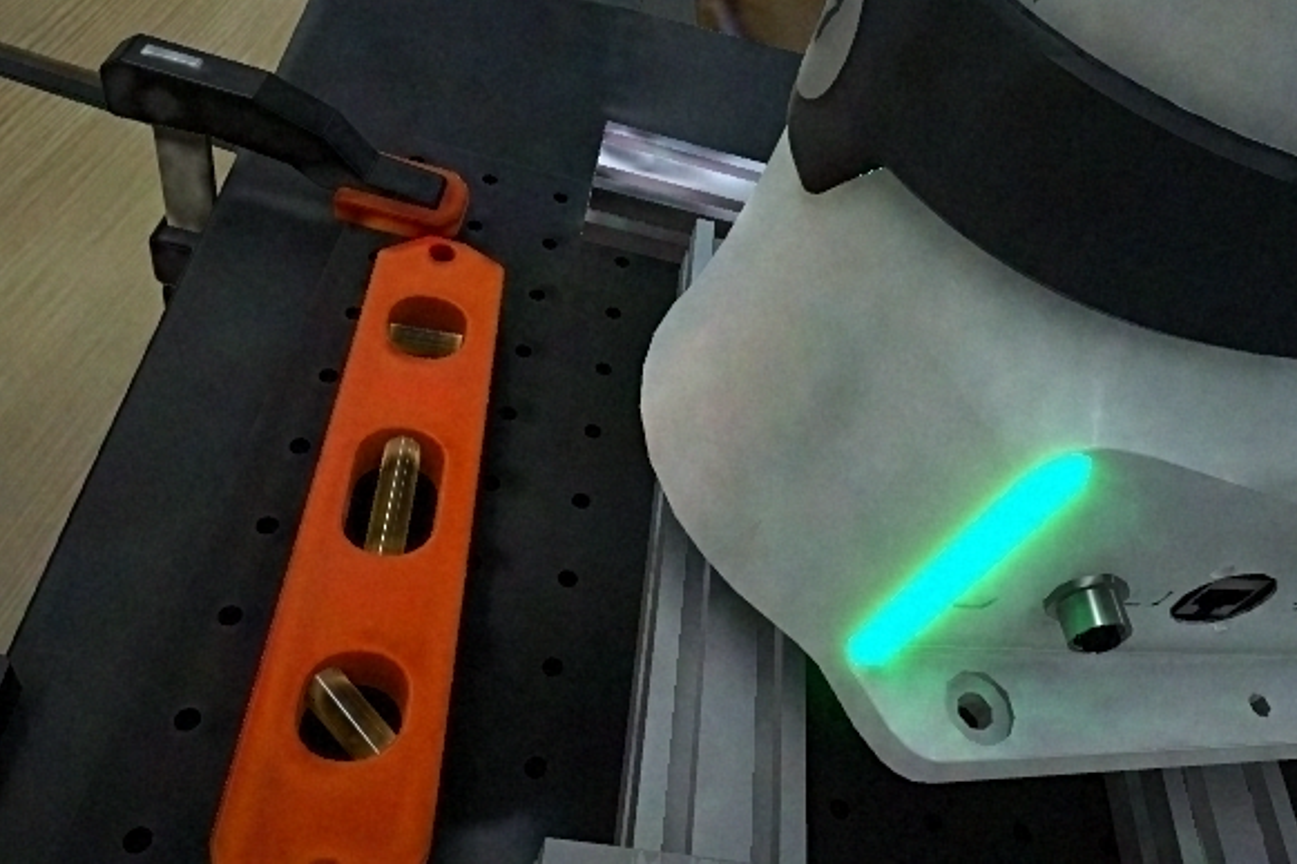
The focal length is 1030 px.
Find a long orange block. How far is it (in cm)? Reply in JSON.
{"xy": [434, 282], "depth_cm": 30.4}
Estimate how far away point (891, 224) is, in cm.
18.1
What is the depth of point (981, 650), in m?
0.234
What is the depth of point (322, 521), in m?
0.242
